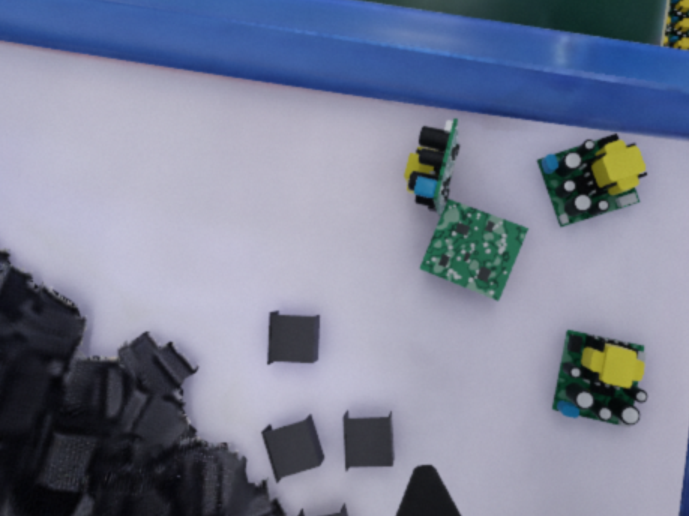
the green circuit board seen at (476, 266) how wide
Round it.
Maybe 3cm.
